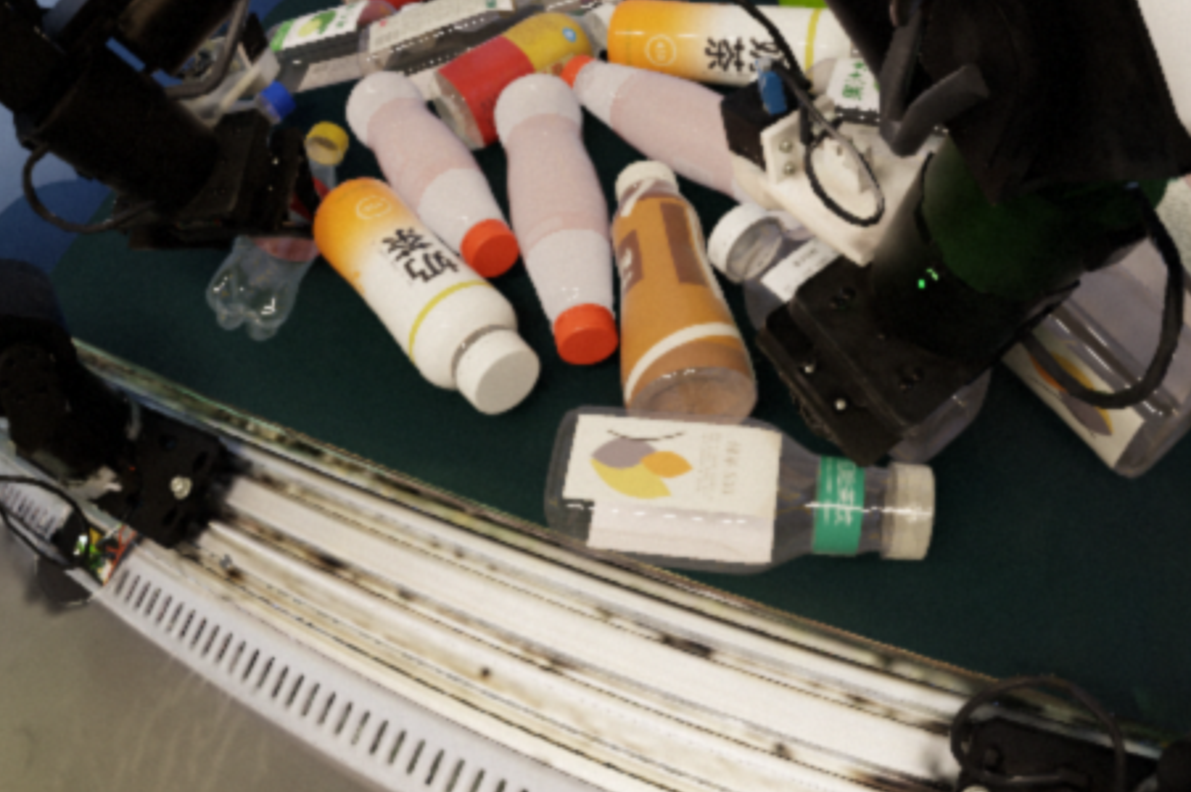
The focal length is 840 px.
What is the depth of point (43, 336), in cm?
35.2
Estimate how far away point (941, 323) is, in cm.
26.6
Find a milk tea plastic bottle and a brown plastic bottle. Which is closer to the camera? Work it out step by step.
Milk tea plastic bottle: pixel (431, 281), depth ≈ 41.4 cm
Brown plastic bottle: pixel (666, 328), depth ≈ 37.0 cm
Comparison: 37.0 < 41.4
Closer: brown plastic bottle
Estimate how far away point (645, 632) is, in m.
0.377
